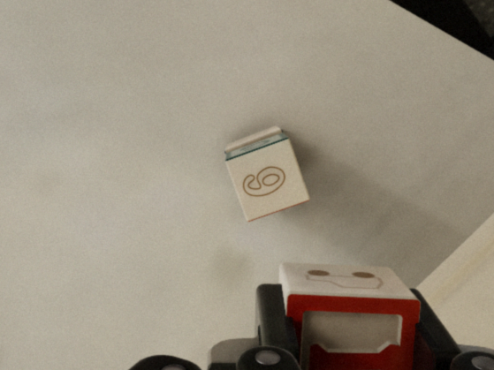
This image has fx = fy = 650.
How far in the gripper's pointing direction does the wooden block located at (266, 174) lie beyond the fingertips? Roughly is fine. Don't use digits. Twelve centimetres.
